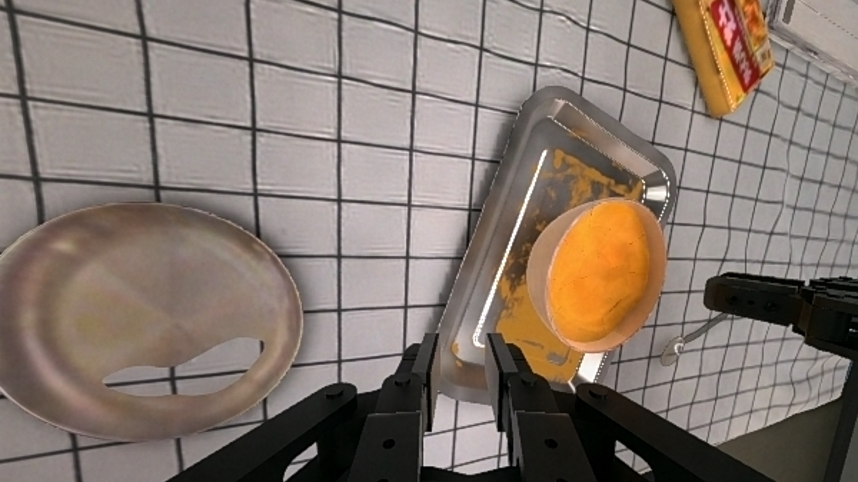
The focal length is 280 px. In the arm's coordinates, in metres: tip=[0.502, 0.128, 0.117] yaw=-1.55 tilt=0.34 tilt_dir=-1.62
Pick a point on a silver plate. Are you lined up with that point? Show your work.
Silver plate: at (99, 313)
Spot straight below the gripper: (417, 297)
Gap right in the image ≈ -0.180 m
Gap up in the image ≈ 0.008 m (measured in the arm's xy plane; from this camera angle, the point appears below the landing spot)
Image right, in the arm's axes = (cos(yaw), sin(yaw)) = (cos(-1.55), sin(-1.55)) = (0.021, -1.000)
Image up, in the arm's axes = (-sin(yaw), cos(yaw)) = (1.000, 0.021)
Move = gap right * image right + gap up * image up = -0.180 * (0.021, -1.000) + 0.008 * (1.000, 0.021) = (0.004, 0.180) m
Goal = tip + move = (0.502, 0.128) + (0.004, 0.180) = (0.506, 0.308) m
Distance to move = sqrt(0.004^2 + 0.180^2) = 0.180 m
Lined up (within 0.02 m)? 0.180 >= 0.02, so no
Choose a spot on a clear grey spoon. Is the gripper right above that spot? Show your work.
Clear grey spoon: at (674, 352)
Spot straight below the gripper: (417, 297)
Gap right in the image ≈ 0.304 m
Gap up in the image ≈ -0.098 m
Image right, in the arm's axes = (cos(yaw), sin(yaw)) = (cos(-1.55), sin(-1.55)) = (0.021, -1.000)
Image up, in the arm's axes = (-sin(yaw), cos(yaw)) = (1.000, 0.021)
Move = gap right * image right + gap up * image up = 0.304 * (0.021, -1.000) + (-0.098) * (1.000, 0.021) = (-0.092, -0.306) m
Goal = tip + move = (0.502, 0.128) + (-0.092, -0.306) = (0.410, -0.178) m
Distance to move = sqrt((-0.092)^2 + (-0.306)^2) = 0.320 m
Lined up (within 0.02 m)? 0.320 >= 0.02, so no
